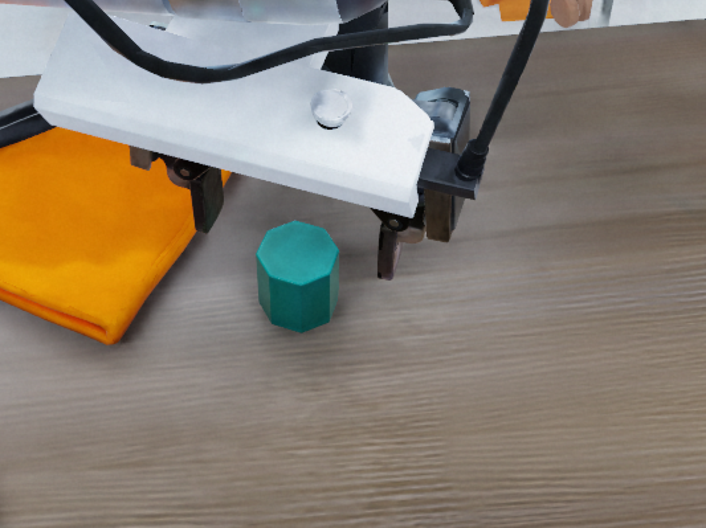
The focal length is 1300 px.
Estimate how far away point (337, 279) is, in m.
0.641
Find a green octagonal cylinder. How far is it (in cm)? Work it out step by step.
Location: (314, 293)
Endpoints: (297, 220), (297, 331)
Apparent span = 331 - 220 = 111 px
True span ~ 5.5 cm
Depth = focal length * true span / apparent span = 1300 * 5.5 / 111 = 64.4 cm
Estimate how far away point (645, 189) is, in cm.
70.0
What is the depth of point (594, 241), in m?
0.679
